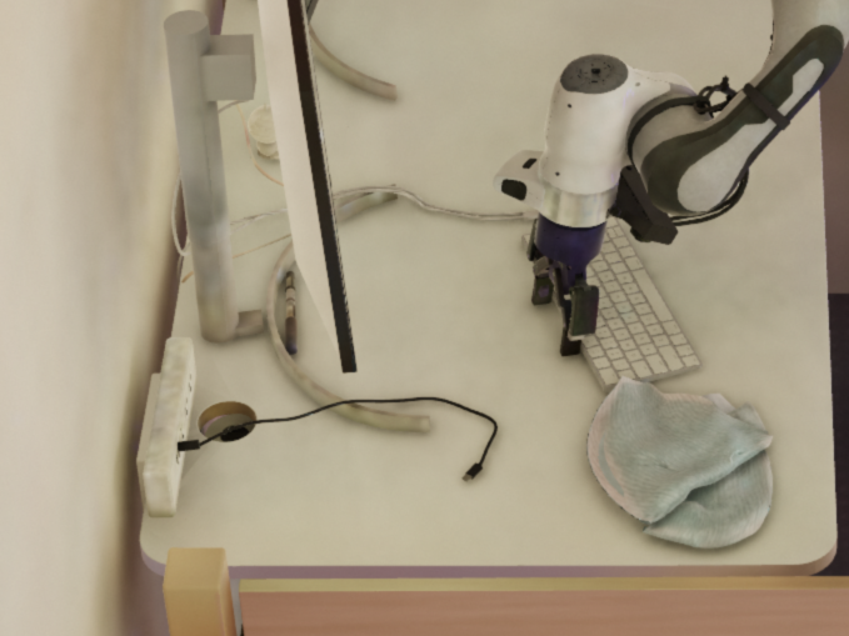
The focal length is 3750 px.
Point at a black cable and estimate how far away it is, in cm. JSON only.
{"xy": [472, 472], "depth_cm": 398.3}
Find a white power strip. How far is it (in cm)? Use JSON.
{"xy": [168, 405], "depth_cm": 398.6}
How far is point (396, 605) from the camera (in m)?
3.803
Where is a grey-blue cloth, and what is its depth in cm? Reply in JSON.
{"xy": [718, 472], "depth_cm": 394.2}
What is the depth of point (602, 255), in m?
4.247
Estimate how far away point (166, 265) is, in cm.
432.0
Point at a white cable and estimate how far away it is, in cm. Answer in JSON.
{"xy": [533, 214], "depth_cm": 430.6}
